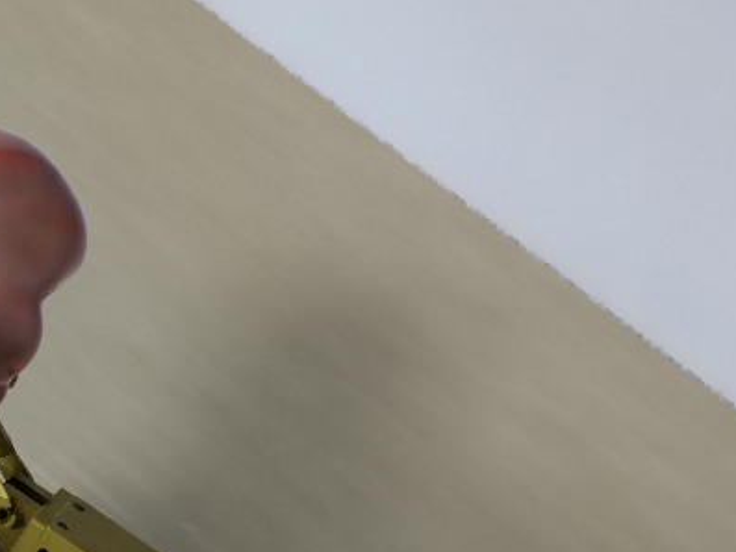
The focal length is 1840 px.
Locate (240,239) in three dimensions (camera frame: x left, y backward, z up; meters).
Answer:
(0.093, -1.334, 0.026)

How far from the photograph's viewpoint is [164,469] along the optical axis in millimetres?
1191

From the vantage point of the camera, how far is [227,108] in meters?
1.42

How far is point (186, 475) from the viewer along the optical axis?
1.19m

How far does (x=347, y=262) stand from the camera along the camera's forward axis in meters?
1.34

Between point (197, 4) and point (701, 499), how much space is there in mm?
565

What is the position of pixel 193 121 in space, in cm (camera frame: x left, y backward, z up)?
(13.3, -140.2, 11.9)

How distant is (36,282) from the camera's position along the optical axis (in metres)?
0.86

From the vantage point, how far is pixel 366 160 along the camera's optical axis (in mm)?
1413

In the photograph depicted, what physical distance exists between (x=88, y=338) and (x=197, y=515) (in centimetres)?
15.7

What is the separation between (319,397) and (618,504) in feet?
0.70

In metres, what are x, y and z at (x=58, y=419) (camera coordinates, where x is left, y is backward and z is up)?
(0.204, -1.198, -0.095)

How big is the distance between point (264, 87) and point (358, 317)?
233mm

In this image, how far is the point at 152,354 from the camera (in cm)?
124.9

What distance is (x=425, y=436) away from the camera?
125.4 centimetres

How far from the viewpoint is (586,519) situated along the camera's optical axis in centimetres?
123.7
